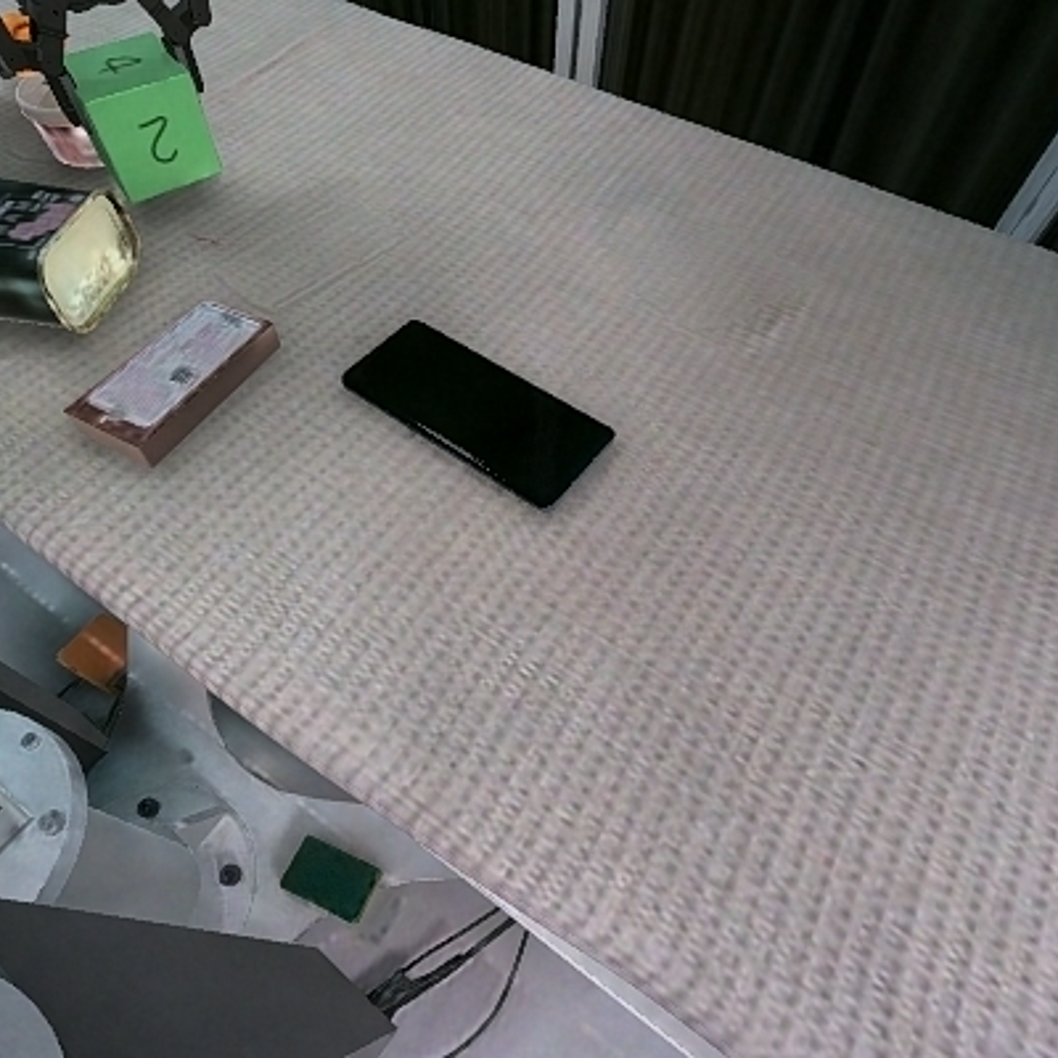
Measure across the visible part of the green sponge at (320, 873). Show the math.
True size ≈ 10.4 cm
Opposite edges: (292, 859), (369, 898)
Size in the image = √((369 - 292)² + (898 - 859)²) = 86 px
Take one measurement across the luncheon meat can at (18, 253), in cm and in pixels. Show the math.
True size ≈ 9.2 cm
Opposite edges: (10, 319), (27, 182)
Size in the image = √((27 - 10)² + (319 - 182)²) = 138 px
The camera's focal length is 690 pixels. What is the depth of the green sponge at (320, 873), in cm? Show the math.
Depth = focal length × true size / size in the image = 690 × 10.4 / 86 = 83.4 cm
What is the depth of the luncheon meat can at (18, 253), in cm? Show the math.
Depth = focal length × true size / size in the image = 690 × 9.2 / 138 = 46.0 cm
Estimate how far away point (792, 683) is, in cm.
34.3
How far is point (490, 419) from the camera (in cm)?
41.7
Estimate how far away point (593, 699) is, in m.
0.336
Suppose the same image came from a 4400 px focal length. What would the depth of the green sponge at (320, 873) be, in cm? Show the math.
Depth = focal length × true size / size in the image = 4400 × 10.4 / 86 = 532.1 cm
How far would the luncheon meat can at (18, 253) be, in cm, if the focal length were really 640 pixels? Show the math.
Depth = focal length × true size / size in the image = 640 × 9.2 / 138 = 42.7 cm
